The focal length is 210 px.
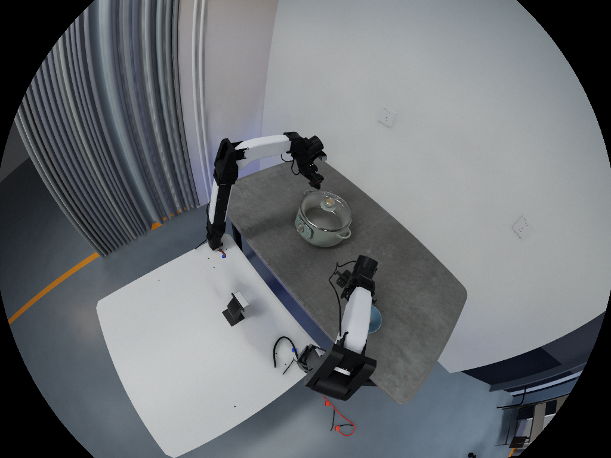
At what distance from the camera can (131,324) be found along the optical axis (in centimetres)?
56.2

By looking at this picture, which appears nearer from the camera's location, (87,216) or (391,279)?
(391,279)

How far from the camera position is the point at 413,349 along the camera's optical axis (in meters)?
0.734

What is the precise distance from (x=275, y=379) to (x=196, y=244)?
142.9 cm

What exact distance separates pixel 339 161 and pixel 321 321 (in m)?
0.986

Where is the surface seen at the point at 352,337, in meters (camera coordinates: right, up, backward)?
(0.085, -0.195, -0.347)

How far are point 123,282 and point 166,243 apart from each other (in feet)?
1.788

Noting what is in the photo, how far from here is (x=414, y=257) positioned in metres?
1.046

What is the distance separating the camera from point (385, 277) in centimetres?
94.0

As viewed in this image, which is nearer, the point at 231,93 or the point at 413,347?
the point at 413,347

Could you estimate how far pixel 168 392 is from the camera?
462mm

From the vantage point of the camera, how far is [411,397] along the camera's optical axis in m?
0.598

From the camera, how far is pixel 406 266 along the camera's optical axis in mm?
999

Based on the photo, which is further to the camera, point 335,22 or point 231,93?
point 231,93

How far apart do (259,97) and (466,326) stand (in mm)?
2328

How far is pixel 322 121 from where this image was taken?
1.269 meters

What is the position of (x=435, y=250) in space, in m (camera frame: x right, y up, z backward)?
(0.745, -0.124, -1.068)
